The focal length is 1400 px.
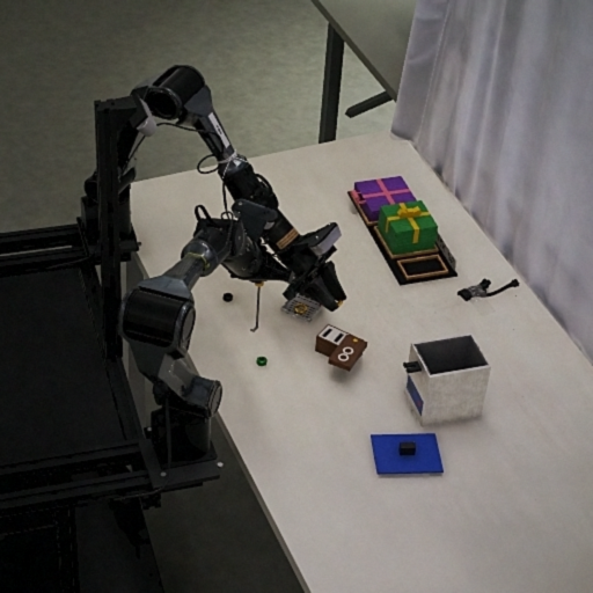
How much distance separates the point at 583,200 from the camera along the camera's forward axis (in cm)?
250.0

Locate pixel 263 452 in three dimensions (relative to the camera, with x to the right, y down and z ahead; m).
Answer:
(-0.056, 0.262, 2.360)

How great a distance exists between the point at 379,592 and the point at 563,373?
62.5 centimetres

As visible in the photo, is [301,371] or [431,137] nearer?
[301,371]

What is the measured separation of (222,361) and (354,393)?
24.5 cm

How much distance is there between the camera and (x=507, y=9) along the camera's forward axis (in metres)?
2.608

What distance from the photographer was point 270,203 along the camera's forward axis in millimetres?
2517

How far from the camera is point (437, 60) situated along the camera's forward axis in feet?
9.597

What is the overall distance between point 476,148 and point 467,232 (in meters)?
0.170

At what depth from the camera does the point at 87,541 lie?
114.11 inches

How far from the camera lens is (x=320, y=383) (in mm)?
2495

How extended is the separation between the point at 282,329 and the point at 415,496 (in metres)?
0.456

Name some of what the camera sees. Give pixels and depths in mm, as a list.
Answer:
- wooden box (338, 354): 2486 mm
- tray (423, 268): 2757 mm
- light grey box (434, 396): 2386 mm
- cube (417, 228): 2751 mm
- cover (400, 452): 2355 mm

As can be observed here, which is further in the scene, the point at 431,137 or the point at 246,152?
the point at 246,152

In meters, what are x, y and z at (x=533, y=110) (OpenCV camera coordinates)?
(0.442, -0.347, 2.618)

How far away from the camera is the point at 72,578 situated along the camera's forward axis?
249.3 centimetres

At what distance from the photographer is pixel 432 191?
2966 mm
